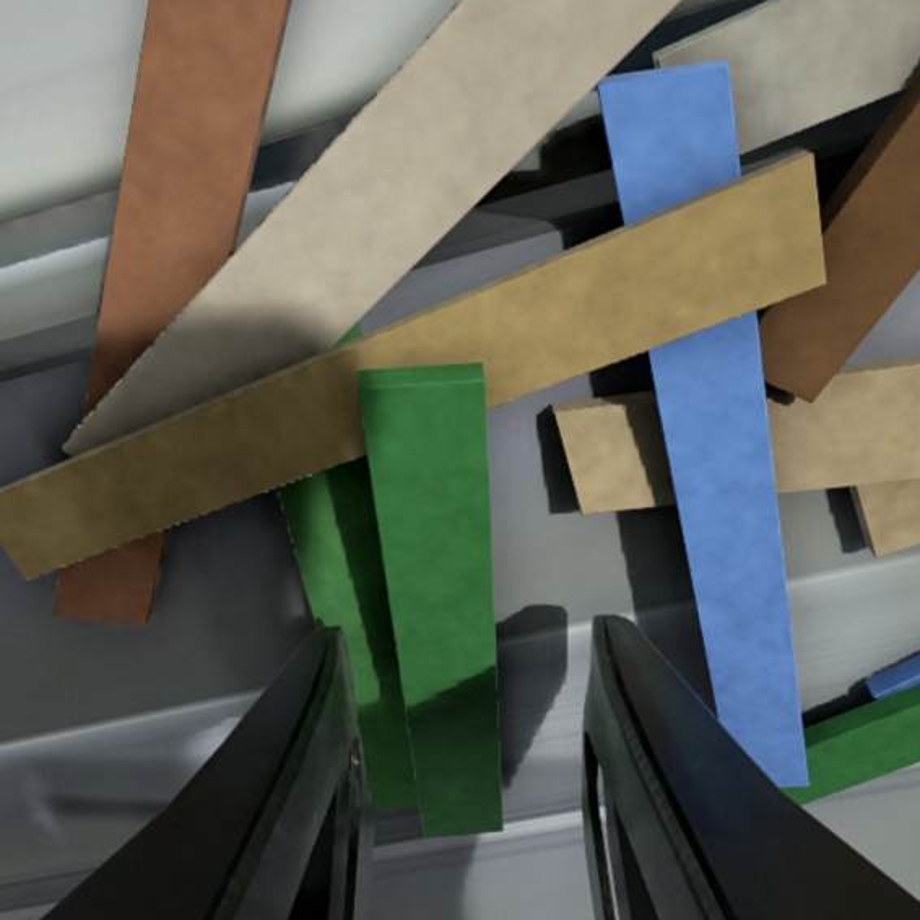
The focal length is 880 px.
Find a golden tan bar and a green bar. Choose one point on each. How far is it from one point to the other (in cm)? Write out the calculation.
Golden tan bar: at (520, 319), depth ≈ 7.6 cm
Green bar: at (452, 649), depth ≈ 9.7 cm
Offset in the image plane ≈ 3.4 cm
Depth offset = 9.7 - 7.6 = 2.1 cm
Distance = √(offset in the image plane² + depth offset²) = √(3.4² + 2.1²) = 4.0 cm
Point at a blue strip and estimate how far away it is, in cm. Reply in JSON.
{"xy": [899, 676], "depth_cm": 11.2}
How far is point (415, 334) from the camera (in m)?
0.08
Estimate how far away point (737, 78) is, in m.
0.07
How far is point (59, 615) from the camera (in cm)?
10.5
